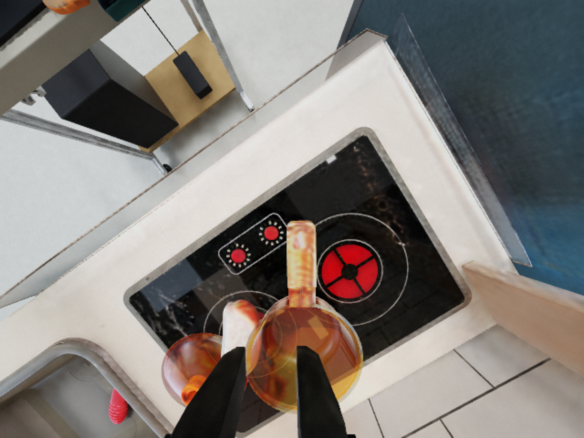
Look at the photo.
Horizontally, point (224, 269) is offset from the gripper to the left.
Horizontally, point (15, 422) is offset from the gripper to the left.
Horizontally, point (150, 379) is offset from the gripper to the left.
In the camera picture, the jaws need to travel toward point (224, 269) by going up.
In the gripper's forward direction, the gap from the tips to point (224, 269) measures 6 centimeters.
